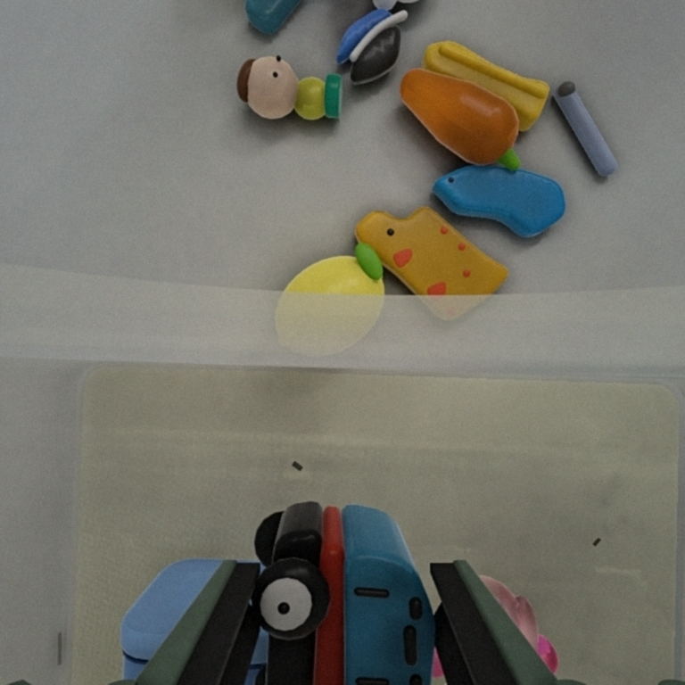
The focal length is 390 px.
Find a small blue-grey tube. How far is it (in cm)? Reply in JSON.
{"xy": [598, 148], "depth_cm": 20.9}
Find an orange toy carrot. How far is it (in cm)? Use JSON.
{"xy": [439, 98], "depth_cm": 19.4}
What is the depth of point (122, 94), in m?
0.222
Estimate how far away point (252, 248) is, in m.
0.220
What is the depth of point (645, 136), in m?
0.218
